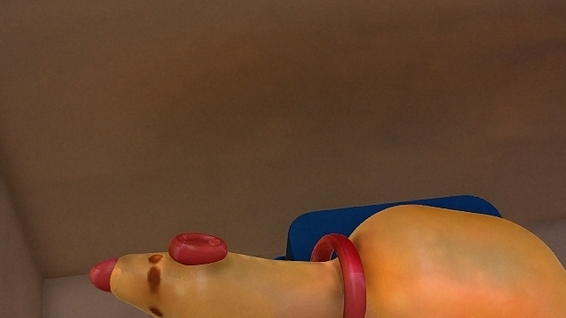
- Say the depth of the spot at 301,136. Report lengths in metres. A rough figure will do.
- 0.22 meters
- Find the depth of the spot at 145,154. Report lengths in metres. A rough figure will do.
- 0.21 meters
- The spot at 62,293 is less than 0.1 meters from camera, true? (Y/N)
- N
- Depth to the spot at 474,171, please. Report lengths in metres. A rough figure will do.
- 0.25 meters
